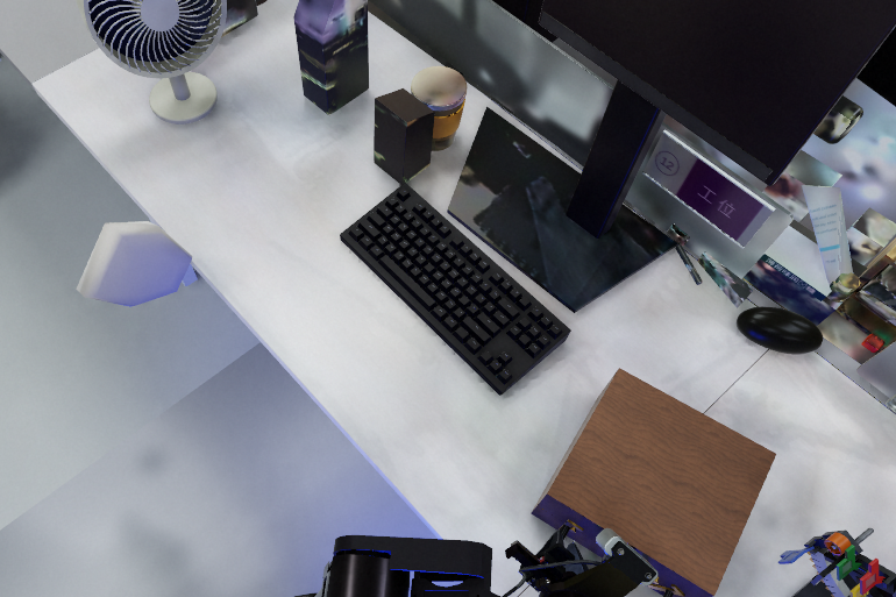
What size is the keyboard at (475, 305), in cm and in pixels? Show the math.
Physical size ≈ 35.9 cm
Edges: (373, 208), (537, 364)
Size in the image = √((537 − 373)² + (364 − 208)²) = 226 px
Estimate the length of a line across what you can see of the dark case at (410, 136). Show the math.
Physical size ≈ 9.5 cm
Edges: (373, 135), (432, 137)
Size in the image = √((432 − 373)² + (137 − 135)²) = 59 px
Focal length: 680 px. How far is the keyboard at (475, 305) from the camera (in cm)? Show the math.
Distance from the camera = focal length × physical size ÷ size in the image = 680 × 35.9 ÷ 226 = 108.0 cm
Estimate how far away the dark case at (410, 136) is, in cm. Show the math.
Distance from the camera = focal length × physical size ÷ size in the image = 680 × 9.5 ÷ 59 = 109.5 cm
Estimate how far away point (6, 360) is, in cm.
183.0
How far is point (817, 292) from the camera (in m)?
0.968
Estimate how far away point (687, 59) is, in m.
0.762
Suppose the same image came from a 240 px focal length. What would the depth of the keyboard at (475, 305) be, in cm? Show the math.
Distance from the camera = focal length × physical size ÷ size in the image = 240 × 35.9 ÷ 226 = 38.1 cm
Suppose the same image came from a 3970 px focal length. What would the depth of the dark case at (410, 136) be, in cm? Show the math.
Distance from the camera = focal length × physical size ÷ size in the image = 3970 × 9.5 ÷ 59 = 639.2 cm
